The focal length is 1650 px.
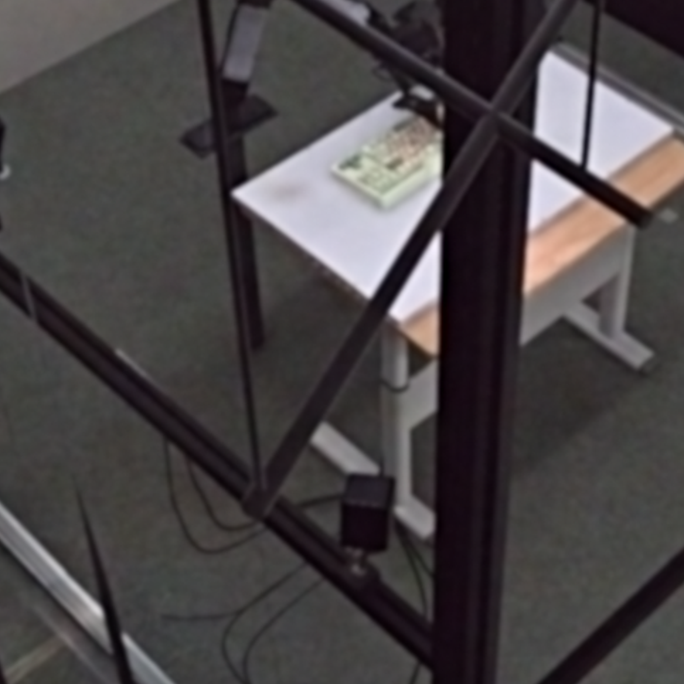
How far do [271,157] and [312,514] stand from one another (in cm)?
119.7

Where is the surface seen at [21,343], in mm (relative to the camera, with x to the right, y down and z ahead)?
(-779, 2, 4068)

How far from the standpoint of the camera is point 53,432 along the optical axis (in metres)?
3.877

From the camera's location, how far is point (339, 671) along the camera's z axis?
3.427 m

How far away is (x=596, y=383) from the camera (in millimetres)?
3912

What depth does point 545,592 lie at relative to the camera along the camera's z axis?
3.532 meters

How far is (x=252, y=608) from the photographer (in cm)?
353.7

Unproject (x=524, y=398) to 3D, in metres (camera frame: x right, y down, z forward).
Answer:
(0.429, 0.133, 3.889)

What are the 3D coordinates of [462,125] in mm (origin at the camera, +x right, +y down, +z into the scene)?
(112, -201, 1526)

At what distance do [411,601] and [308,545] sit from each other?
48.50 inches

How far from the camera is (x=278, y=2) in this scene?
4.967m

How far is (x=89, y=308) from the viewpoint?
162.95 inches

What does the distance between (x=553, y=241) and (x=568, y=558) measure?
73.4 centimetres

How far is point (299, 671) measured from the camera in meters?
3.431

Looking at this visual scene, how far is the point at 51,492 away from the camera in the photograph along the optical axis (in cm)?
376.2

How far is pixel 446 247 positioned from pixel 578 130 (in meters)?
1.917
